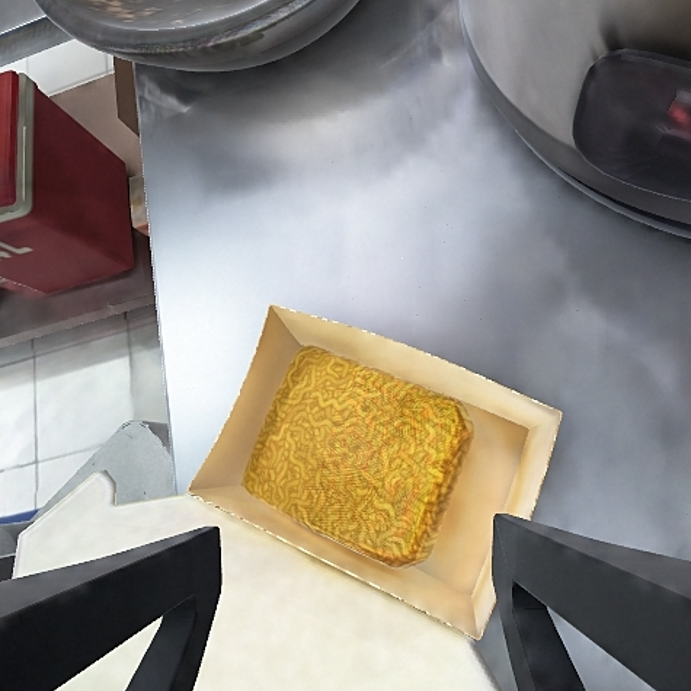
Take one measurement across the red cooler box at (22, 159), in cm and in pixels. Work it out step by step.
Real size ≈ 44.0 cm
Edge pixels: (8, 280), (32, 80)
Size in pixels = sqrt((32 - 8)^2 + (280 - 80)^2) = 201 px
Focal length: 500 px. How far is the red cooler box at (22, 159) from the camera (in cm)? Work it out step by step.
Depth = focal length * real size / size in pixels = 500 * 44.0 / 201 = 109.5 cm
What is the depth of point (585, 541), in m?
0.069
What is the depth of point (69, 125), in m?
1.146
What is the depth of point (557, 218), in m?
0.349
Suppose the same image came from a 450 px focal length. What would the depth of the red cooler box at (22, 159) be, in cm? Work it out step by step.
Depth = focal length * real size / size in pixels = 450 * 44.0 / 201 = 98.5 cm
